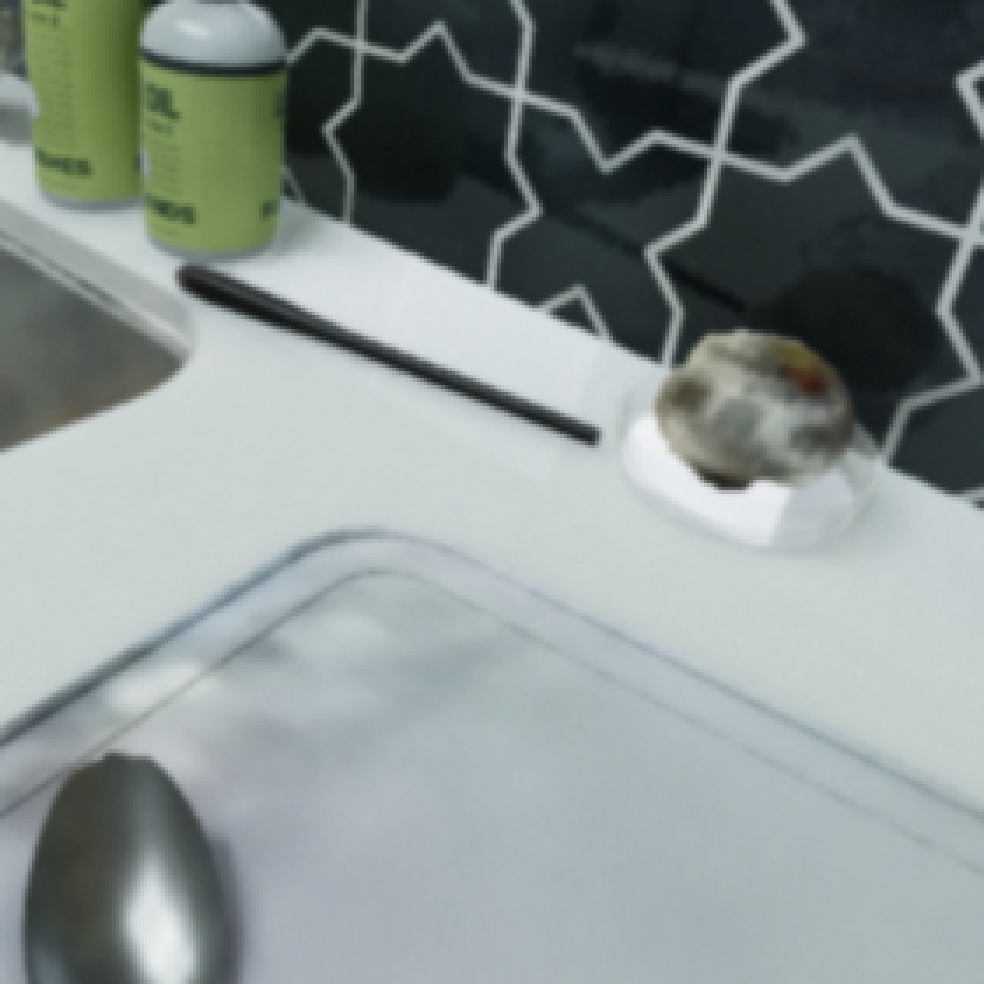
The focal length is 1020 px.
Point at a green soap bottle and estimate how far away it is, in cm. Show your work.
Position in the image: (201, 201)
Opposite edges: (140, 56), (287, 56)
Apparent size = 287 - 140 = 147 px
Actual size: about 6.9 cm
Distance = focal length * actual size / apparent size = 1020 * 6.9 / 147 = 47.9 cm
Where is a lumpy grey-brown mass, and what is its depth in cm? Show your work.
Position in the image: (779, 393)
Opposite edges: (654, 409), (854, 409)
Apparent size = 854 - 654 = 200 px
Actual size: about 7.3 cm
Distance = focal length * actual size / apparent size = 1020 * 7.3 / 200 = 37.2 cm
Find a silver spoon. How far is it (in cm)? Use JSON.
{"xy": [113, 835], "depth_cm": 22.7}
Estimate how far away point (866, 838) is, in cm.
26.9
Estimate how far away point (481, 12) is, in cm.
49.7
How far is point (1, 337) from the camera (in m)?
0.606
